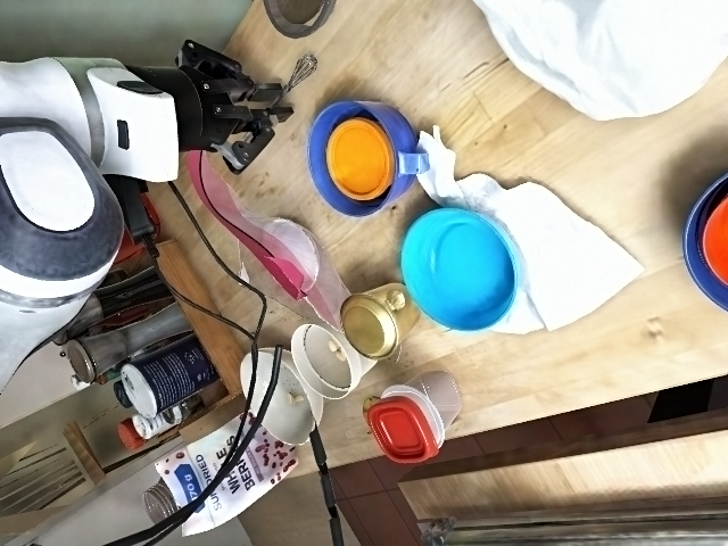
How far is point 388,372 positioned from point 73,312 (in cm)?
34.4

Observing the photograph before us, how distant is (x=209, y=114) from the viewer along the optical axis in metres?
0.468

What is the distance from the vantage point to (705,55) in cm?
28.5

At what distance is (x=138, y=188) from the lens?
0.462 metres

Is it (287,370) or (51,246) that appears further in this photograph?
(287,370)

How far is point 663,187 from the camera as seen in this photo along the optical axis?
14.35 inches

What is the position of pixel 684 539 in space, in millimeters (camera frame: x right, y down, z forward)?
(283, 236, 444)

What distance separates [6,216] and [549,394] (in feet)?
1.480

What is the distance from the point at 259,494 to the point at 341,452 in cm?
14.9

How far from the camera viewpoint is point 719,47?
0.281 m

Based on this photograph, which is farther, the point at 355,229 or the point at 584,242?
the point at 355,229

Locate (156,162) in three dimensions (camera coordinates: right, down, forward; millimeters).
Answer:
(-153, -82, 369)

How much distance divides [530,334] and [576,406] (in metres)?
0.077

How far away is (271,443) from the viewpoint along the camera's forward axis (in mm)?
762

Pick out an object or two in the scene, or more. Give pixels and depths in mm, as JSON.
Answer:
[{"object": "light blue bowl", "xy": [472, 283], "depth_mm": 483}, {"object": "dark blue canister", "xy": [188, 361], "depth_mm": 737}, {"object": "small metal whisk", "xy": [280, 98], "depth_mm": 561}, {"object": "pink plastic bag", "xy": [313, 269], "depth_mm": 568}]

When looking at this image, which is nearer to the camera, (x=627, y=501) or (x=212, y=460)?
(x=627, y=501)

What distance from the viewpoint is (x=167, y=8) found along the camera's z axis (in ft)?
1.669

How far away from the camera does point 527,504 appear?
60.4 centimetres
